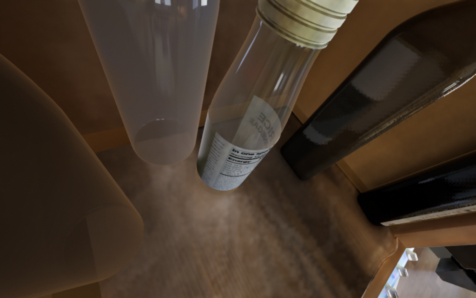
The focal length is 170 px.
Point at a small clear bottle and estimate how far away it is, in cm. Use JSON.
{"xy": [254, 114], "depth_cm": 8.9}
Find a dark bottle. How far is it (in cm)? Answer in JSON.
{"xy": [400, 77], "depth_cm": 12.0}
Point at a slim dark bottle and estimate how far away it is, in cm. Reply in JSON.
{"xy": [398, 206], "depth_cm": 19.4}
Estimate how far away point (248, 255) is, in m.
0.164
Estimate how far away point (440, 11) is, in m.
0.104
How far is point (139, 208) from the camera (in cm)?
15.8
